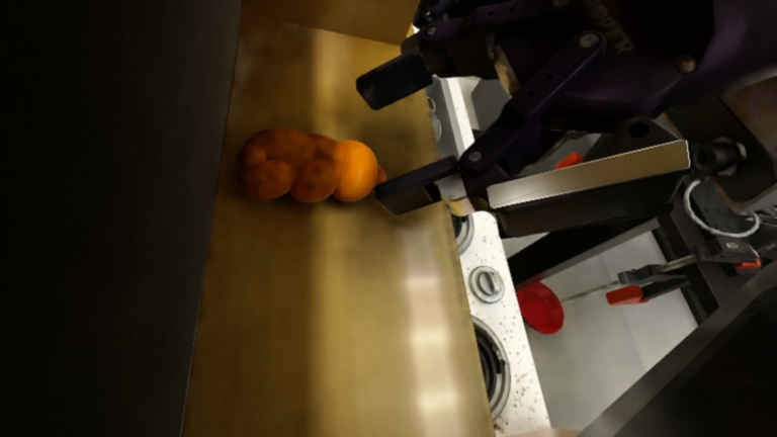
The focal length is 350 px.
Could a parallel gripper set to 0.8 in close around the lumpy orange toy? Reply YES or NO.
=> NO.
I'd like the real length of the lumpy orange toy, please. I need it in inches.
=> 3
